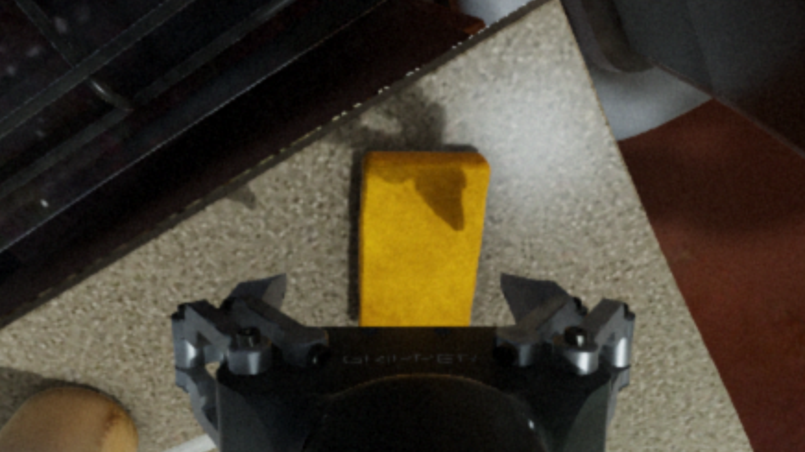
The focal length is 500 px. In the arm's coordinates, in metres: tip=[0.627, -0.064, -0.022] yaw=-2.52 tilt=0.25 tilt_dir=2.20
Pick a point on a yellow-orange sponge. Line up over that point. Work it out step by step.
Yellow-orange sponge: pixel (407, 264)
Spot straight below the gripper: (389, 244)
Error right in the image ≈ 0.010 m
Error up in the image ≈ -0.012 m
Image right, in the arm's axes = (cos(yaw), sin(yaw)) = (cos(-2.52), sin(-2.52)) = (-0.813, -0.582)
Image up, in the arm's axes = (-sin(yaw), cos(yaw)) = (0.582, -0.813)
Move = error right × image right + error up × image up = 0.010 × (-0.813, -0.582) + (-0.012) × (0.582, -0.813) = (-0.015, 0.004) m
Goal = tip + move = (0.627, -0.064) + (-0.015, 0.004) = (0.612, -0.060) m
Length of the move = √((-0.015)² + 0.004²) = 0.016 m
Already lined up (within 0.02 m)? 0.016 < 0.02, so yes
